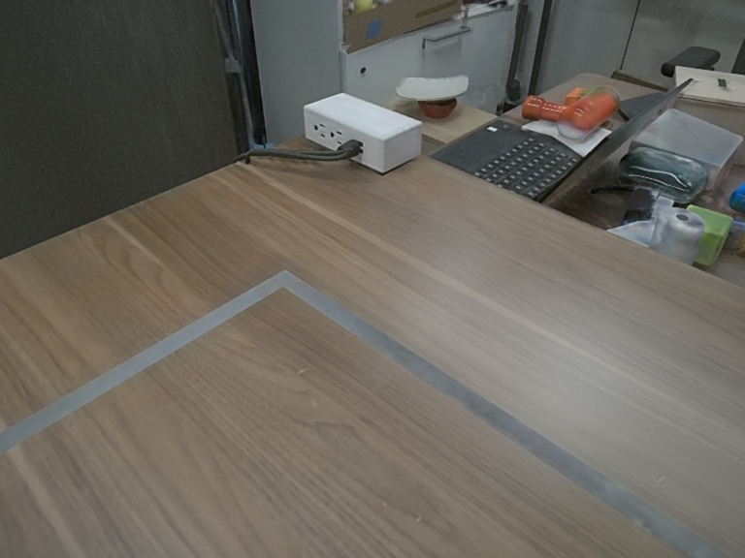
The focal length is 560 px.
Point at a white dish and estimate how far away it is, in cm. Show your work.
Location: (429, 86)
Edges: (395, 90), (467, 86)
Apparent span = √((467 − 395)² + (90 − 86)²) = 72 px
Real span ≈ 17.7 cm
Distance = focal length × real span ÷ apparent span = 560 × 17.7 ÷ 72 = 137.7 cm
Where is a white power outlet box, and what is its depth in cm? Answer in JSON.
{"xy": [381, 136], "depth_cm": 63.3}
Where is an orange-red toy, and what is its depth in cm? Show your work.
Location: (592, 103)
Edges: (534, 121), (617, 108)
Apparent span = √((617 − 534)² + (121 − 108)²) = 84 px
Real span ≈ 14.7 cm
Distance = focal length × real span ÷ apparent span = 560 × 14.7 ÷ 84 = 98.0 cm
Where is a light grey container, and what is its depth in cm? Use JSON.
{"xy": [691, 133], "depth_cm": 87.0}
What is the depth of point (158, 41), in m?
1.698
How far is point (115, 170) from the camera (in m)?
1.776
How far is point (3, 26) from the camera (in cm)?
139.4
